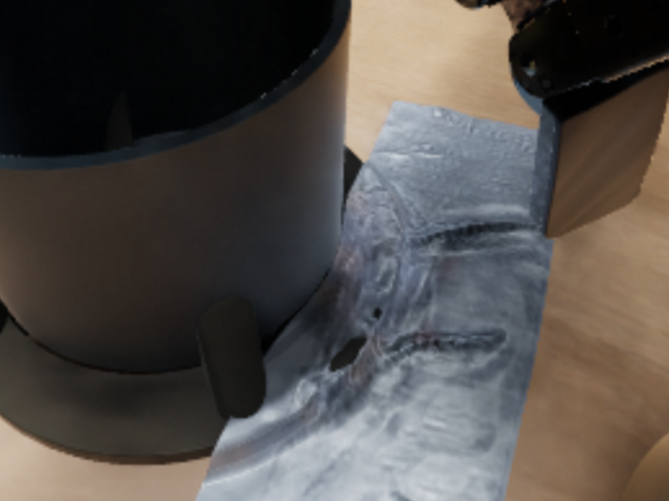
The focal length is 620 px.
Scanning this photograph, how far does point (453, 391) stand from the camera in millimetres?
128

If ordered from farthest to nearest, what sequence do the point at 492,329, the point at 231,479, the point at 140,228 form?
the point at 492,329, the point at 231,479, the point at 140,228

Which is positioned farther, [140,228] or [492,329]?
[492,329]

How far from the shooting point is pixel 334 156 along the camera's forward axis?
0.356 ft

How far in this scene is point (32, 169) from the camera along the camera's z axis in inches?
2.83

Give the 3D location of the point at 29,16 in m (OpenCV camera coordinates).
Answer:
(-0.066, -0.051, 0.124)

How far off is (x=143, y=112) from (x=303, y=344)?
80 millimetres

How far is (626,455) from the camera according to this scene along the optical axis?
12.3 cm

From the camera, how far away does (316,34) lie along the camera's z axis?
12.1 cm

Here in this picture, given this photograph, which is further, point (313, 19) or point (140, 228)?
point (313, 19)

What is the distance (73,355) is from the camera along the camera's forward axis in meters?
0.115

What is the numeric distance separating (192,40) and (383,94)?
0.065m

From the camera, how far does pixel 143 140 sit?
0.167 meters

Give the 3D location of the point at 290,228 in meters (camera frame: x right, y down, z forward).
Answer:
(-0.008, -0.004, 0.104)

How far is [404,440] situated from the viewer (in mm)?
122

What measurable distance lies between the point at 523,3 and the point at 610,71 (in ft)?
0.116

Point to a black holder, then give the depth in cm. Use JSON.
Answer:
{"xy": [151, 58], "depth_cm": 14.9}

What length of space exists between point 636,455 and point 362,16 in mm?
157
